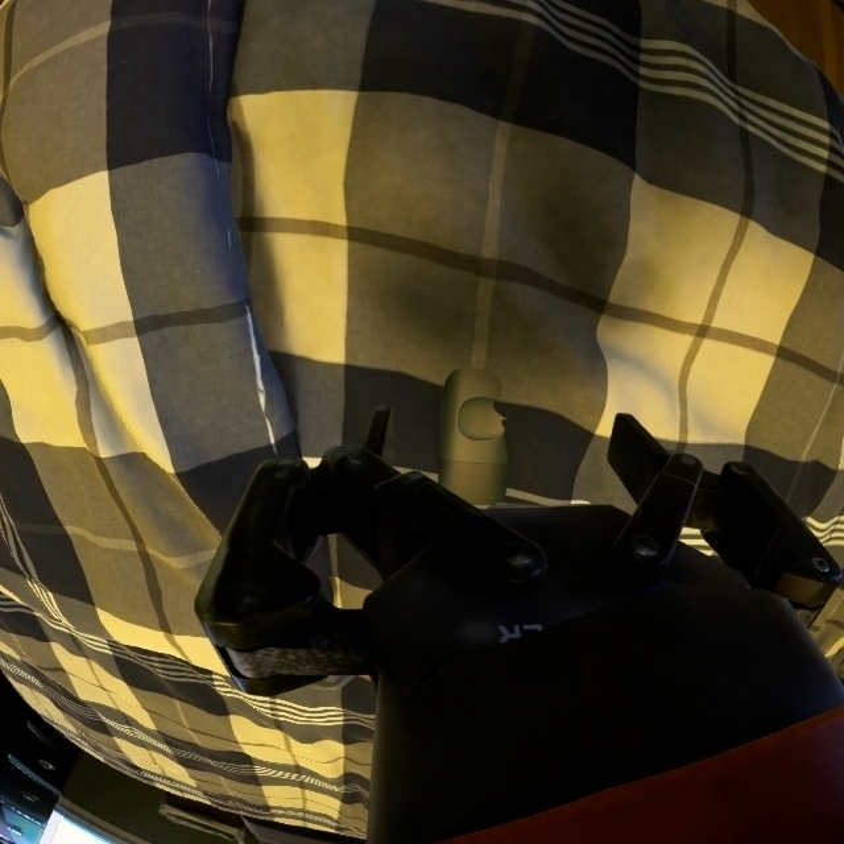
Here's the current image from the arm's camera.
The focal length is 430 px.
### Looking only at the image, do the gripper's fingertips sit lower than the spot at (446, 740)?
No

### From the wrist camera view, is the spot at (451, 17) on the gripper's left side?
Yes

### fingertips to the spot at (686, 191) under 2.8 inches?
No

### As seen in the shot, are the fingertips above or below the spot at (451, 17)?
Below

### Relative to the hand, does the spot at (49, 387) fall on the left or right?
left

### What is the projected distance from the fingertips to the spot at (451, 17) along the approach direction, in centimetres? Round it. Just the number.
6

